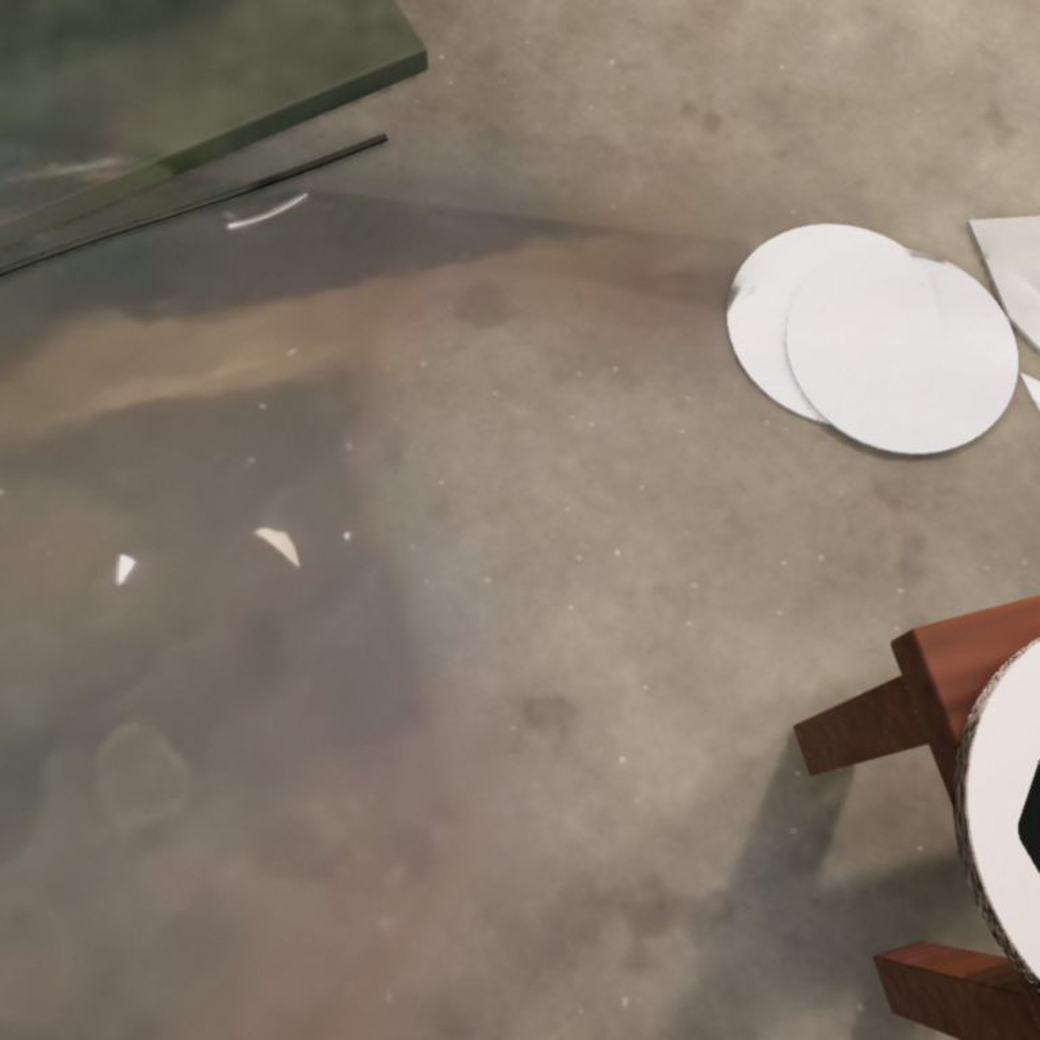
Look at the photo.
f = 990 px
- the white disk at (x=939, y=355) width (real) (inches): 8.0
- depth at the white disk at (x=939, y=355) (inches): 34.4
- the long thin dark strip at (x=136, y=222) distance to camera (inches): 35.6
